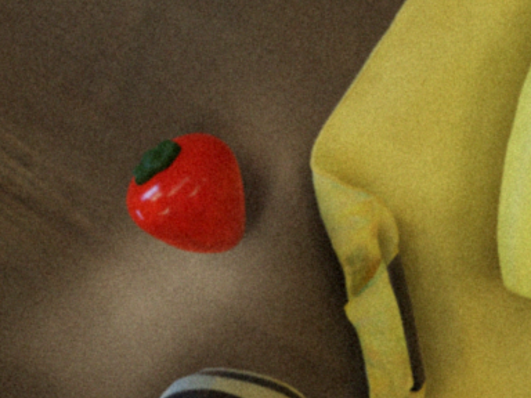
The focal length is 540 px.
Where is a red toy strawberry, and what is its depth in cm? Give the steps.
Position in the image: (190, 169)
Endpoints: (185, 134), (185, 251)
Size in pixels = 251 - 134 = 117 px
True size ≈ 4.0 cm
Distance from the camera = focal length * true size / size in pixels = 540 * 4.0 / 117 = 18.5 cm
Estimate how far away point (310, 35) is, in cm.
19.2
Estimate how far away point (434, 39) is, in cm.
18.1
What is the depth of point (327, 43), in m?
0.19
